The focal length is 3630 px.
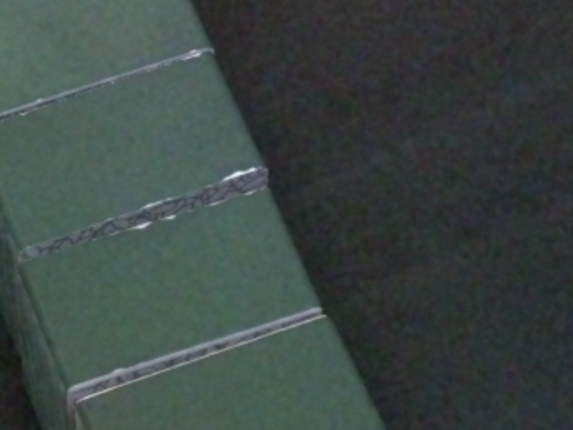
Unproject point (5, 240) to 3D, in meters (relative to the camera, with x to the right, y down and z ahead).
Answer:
(-0.039, 0.004, 0.510)

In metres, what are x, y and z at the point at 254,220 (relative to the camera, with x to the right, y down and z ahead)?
(-0.005, 0.001, 0.506)

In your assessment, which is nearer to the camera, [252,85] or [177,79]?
[177,79]

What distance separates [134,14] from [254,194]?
0.110ft

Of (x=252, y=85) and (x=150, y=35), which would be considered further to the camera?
(x=252, y=85)

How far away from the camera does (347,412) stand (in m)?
0.49

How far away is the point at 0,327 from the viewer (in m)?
0.54

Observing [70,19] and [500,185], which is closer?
[70,19]

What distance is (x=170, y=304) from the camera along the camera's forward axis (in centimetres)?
49.8

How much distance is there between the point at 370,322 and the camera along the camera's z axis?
541 mm

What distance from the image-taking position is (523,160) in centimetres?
55.6

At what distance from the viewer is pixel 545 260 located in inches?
21.56

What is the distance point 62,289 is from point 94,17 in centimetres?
4.4

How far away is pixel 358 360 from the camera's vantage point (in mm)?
537

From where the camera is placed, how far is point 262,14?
22.32 inches

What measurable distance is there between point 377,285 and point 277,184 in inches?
0.90

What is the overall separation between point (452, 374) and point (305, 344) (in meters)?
0.05
